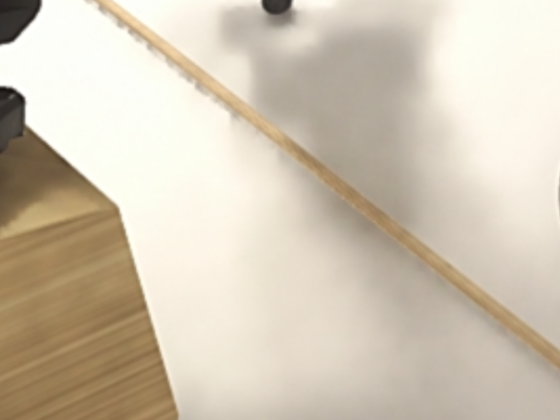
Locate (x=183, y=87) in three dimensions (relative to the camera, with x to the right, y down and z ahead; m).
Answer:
(-0.050, -0.063, 0.777)

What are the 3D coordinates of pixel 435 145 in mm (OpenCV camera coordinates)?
(74, -30, 719)

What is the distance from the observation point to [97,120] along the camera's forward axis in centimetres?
76.7

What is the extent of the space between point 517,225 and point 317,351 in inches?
4.35

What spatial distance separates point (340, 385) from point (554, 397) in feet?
0.285

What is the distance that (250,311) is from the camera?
65.8 centimetres

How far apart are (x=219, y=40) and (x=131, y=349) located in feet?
0.874

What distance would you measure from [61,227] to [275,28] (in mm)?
306

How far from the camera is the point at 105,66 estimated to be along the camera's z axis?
79.9 centimetres

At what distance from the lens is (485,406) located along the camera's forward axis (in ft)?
1.979

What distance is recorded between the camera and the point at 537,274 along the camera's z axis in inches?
25.61

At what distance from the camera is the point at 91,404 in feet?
1.901

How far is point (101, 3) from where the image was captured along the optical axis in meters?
0.830

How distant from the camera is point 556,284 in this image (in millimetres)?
645

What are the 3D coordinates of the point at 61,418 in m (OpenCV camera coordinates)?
(-0.083, 0.079, 0.573)

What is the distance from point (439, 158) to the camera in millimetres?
712
